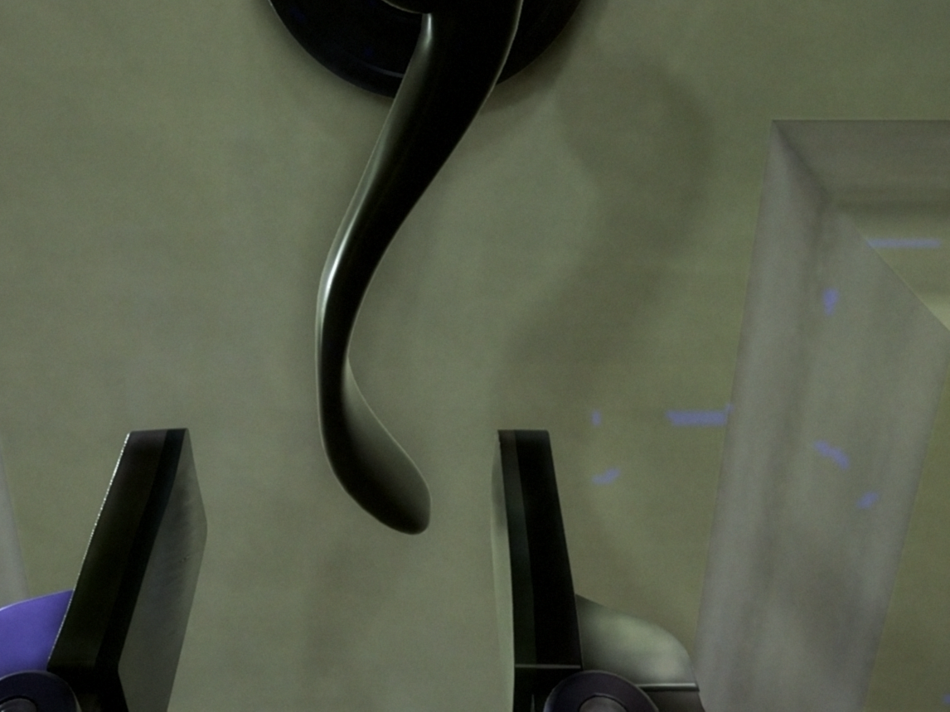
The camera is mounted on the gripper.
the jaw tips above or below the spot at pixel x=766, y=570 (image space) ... above
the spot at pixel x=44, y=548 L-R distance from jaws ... 8 centimeters to the left
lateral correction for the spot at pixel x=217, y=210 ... 3 centimeters to the left
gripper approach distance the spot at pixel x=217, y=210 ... 8 centimeters
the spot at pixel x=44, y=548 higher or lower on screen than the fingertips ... lower
